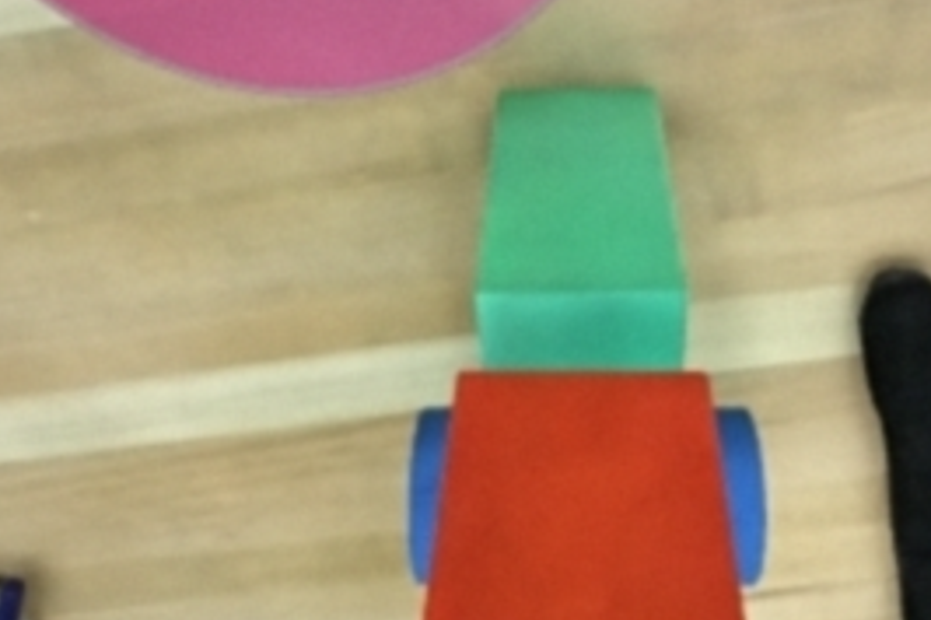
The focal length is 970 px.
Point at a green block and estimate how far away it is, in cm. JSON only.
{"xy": [547, 236], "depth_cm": 17.8}
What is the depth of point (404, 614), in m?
0.348
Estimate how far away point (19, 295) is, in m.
0.262
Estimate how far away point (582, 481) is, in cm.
12.2
